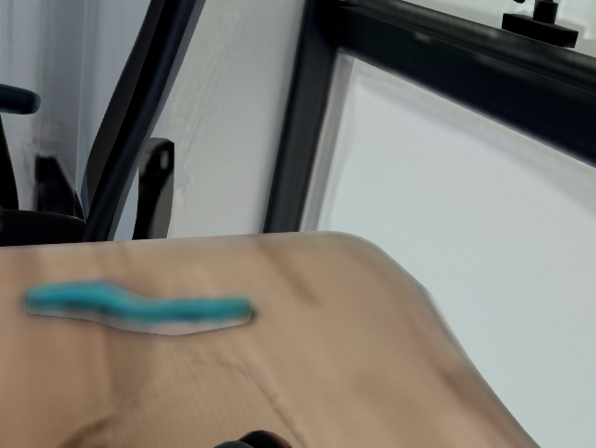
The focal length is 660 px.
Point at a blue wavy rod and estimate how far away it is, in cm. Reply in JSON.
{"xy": [201, 317], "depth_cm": 51.0}
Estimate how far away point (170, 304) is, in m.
0.520
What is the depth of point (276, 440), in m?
0.327
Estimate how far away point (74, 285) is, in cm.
52.3
